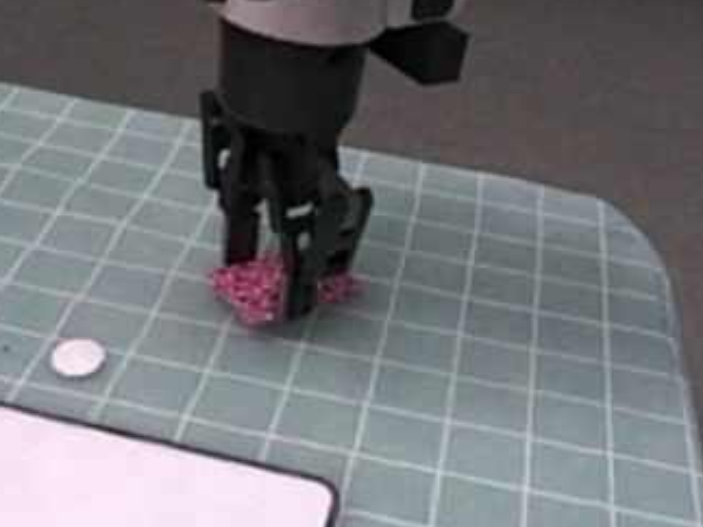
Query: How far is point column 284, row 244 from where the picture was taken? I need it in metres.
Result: From where the picture was taken, point column 284, row 244 is about 0.488 m away.
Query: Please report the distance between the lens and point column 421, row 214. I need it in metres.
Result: The estimated depth of point column 421, row 214 from the camera is 0.659 m.
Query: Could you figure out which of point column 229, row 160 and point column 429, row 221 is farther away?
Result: Comparing how far point column 229, row 160 and point column 429, row 221 are from the camera, the farther is point column 429, row 221.
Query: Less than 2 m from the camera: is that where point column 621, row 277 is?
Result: Yes.
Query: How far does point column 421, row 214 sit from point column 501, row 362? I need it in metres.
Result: In the real scene, point column 501, row 362 and point column 421, row 214 are separated by 0.161 m, point to point.
